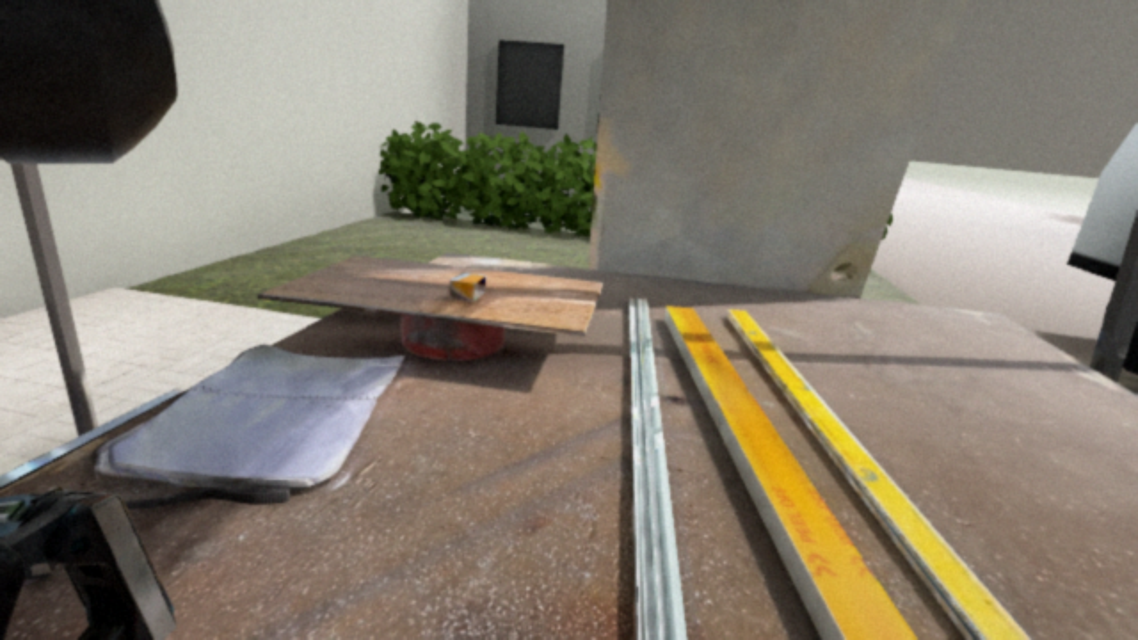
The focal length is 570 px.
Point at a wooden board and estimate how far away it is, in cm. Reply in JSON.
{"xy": [381, 280], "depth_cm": 84.2}
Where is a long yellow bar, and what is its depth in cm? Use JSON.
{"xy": [863, 600], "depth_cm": 39.8}
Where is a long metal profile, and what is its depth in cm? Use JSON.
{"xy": [651, 621], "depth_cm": 39.1}
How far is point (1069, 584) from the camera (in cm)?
46.6
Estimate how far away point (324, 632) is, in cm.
37.2
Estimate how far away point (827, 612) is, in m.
0.389
